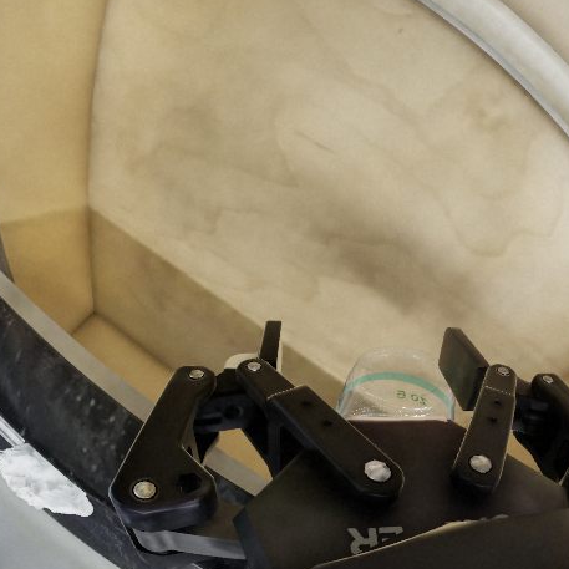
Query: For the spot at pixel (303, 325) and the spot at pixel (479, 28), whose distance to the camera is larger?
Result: The spot at pixel (303, 325)
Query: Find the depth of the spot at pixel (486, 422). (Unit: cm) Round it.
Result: 8 cm
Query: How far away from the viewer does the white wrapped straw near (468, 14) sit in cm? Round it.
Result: 9 cm
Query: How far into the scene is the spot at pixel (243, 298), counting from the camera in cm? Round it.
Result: 24 cm
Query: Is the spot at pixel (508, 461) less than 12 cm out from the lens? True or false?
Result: True
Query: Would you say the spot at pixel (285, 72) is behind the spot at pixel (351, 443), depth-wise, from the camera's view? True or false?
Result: True
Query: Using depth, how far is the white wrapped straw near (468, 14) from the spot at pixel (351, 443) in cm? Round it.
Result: 13 cm
